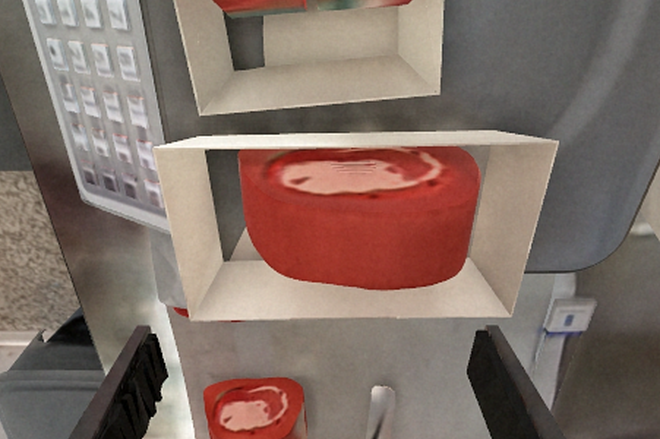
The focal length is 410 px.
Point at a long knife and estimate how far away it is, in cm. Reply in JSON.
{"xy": [379, 430], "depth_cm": 43.4}
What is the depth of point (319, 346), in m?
0.39
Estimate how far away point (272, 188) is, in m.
0.14
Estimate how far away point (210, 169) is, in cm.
18.8
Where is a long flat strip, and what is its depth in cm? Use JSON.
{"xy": [545, 370], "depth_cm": 40.2}
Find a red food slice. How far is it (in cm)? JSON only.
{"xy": [250, 423], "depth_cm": 36.5}
